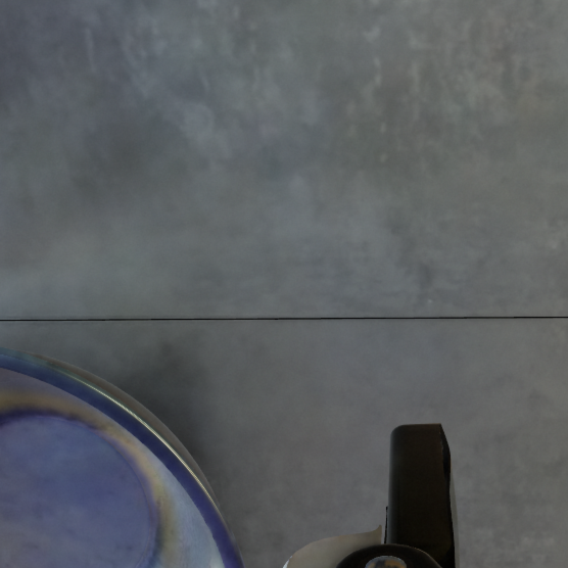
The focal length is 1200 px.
Tell me how far into the scene point [355, 151] sits, measured from the camera.

432 mm

What's the camera's distance to point [82, 175]?

454 mm

What's the depth to point [262, 37]?

427 mm

Please give distance of point [55, 101] from point [355, 151].

109 mm

If I'm looking through this camera, how far away is point [167, 81]?

438 mm

What's the z-distance of point [222, 24] from the camera?

429 mm

